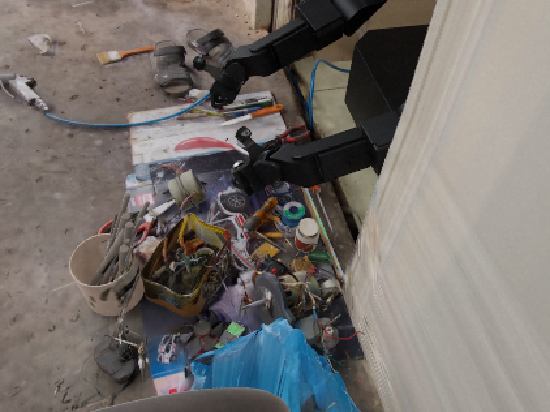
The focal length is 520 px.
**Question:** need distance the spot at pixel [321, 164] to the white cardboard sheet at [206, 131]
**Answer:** Around 45.3 cm.

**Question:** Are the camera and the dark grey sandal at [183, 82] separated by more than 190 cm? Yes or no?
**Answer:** No.

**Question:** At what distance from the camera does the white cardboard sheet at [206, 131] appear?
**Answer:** I'd say 137.2 cm.

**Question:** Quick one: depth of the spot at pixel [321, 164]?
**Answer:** That's 103.2 cm.

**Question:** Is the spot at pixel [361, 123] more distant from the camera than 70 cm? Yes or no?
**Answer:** Yes.

